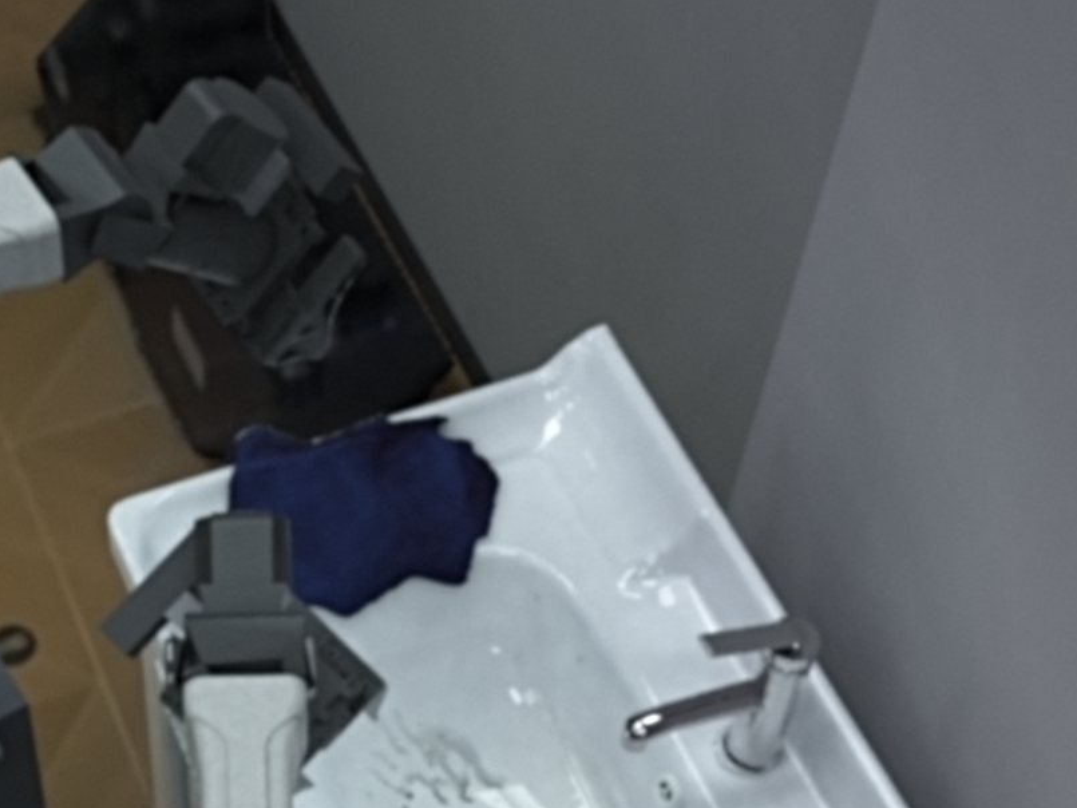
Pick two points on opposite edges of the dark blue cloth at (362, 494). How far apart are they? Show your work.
Real size ~ 15.2 cm
Edges: (356, 424), (373, 603)
Size in pixels = sqrt((373 - 356)**2 + (603 - 424)**2) = 180 px
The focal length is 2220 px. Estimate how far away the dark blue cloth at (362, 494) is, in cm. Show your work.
Distance = focal length * real size / size in pixels = 2220 * 15.2 / 180 = 187.5 cm
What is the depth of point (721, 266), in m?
2.044
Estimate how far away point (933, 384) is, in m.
1.639
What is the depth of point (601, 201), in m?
2.257
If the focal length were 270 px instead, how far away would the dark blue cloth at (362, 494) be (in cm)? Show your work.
Distance = focal length * real size / size in pixels = 270 * 15.2 / 180 = 22.8 cm
